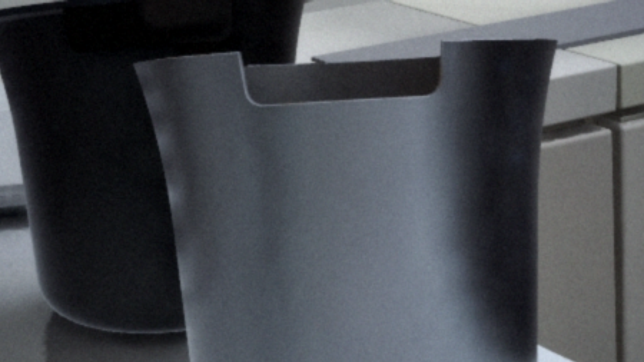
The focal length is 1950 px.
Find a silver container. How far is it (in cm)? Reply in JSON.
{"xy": [351, 278], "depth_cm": 73.8}
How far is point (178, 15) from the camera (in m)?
0.855
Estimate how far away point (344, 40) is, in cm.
212.7
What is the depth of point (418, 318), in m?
0.747
